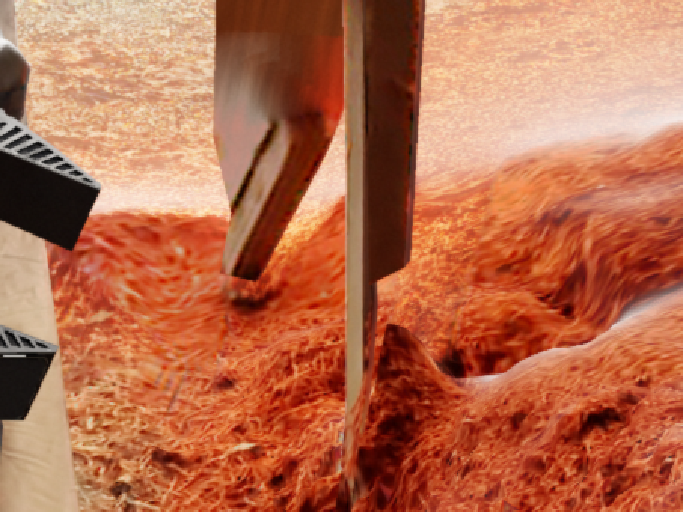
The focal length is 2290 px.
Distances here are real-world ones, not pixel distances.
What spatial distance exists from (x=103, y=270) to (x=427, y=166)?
392 mm

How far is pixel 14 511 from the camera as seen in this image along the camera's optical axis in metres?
0.903

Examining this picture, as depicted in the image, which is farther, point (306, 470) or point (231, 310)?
point (231, 310)

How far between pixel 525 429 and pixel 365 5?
16.06 inches

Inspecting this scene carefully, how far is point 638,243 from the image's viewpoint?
2077 mm

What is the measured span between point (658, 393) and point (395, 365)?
318 millimetres

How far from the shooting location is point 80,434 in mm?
2245

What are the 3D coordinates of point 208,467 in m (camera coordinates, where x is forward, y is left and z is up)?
(2.192, 0.127, -0.203)

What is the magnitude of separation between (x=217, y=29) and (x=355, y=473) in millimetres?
484

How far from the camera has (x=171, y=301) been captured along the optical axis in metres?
2.468

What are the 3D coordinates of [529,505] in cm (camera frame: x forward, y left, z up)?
(169.9, -13.9, -18.4)

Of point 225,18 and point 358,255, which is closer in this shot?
point 358,255

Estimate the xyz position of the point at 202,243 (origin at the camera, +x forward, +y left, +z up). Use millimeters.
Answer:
(2458, 149, 14)

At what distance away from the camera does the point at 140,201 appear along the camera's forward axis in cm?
256.3

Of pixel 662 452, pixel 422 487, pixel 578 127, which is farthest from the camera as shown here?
pixel 578 127

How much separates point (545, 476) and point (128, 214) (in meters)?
0.841

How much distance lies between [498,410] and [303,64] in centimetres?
50.5

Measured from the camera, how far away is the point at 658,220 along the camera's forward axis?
2.115 metres

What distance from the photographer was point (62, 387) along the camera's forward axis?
3.229 ft

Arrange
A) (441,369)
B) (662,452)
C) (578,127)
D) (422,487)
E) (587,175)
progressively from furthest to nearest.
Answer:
(578,127)
(587,175)
(441,369)
(422,487)
(662,452)

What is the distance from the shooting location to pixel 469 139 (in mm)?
2614

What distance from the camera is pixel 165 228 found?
244.8cm

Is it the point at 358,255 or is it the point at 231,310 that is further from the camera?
the point at 231,310
